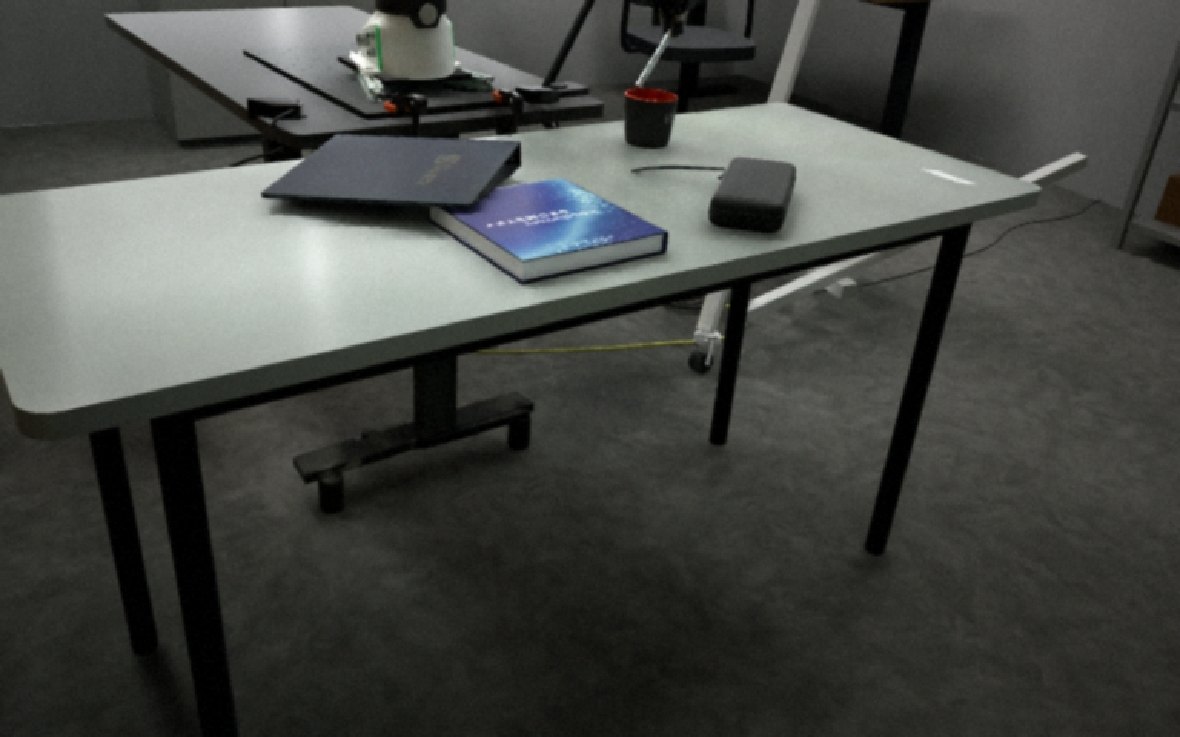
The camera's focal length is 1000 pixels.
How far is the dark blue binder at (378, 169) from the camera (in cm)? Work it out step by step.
Physical span ≈ 29.6 cm
Endpoints: (295, 166), (509, 175)
Span in the image = sqrt((509 - 295)^2 + (175 - 166)^2) = 214 px
Depth = focal length * physical span / span in the image = 1000 * 29.6 / 214 = 138.3 cm
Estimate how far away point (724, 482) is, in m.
2.119
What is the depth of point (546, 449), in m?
2.186
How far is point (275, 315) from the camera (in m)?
1.038
